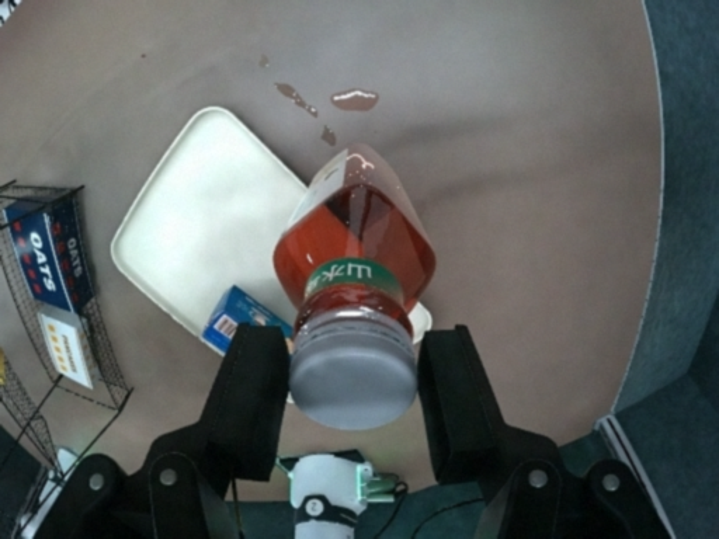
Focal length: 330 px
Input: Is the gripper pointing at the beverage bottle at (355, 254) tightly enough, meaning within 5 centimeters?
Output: Yes.
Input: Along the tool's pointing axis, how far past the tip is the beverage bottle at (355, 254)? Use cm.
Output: ~2.9 centimeters.
